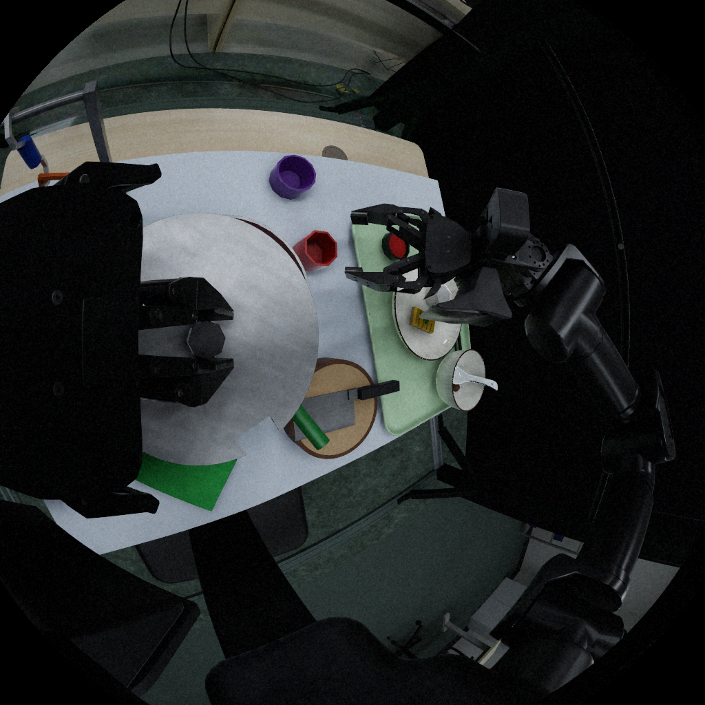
1. is the rail stand at x=102, y=140 more distant from the lens than the cleaver at x=341, y=405
Yes or no?
no
2. Let me know the depth of the red cup at x=323, y=247.
0.386 metres
3. For the log: distance between the purple container at x=295, y=173 and the red cup at x=323, y=247?
0.122 metres
4. For this image, determine the depth of the surface at x=114, y=531.
0.237 metres
5. Guess how far the purple container at x=295, y=173 is from the lens.
0.357 metres
6. The surface at x=346, y=656 is how far from the camera?
0.157 metres
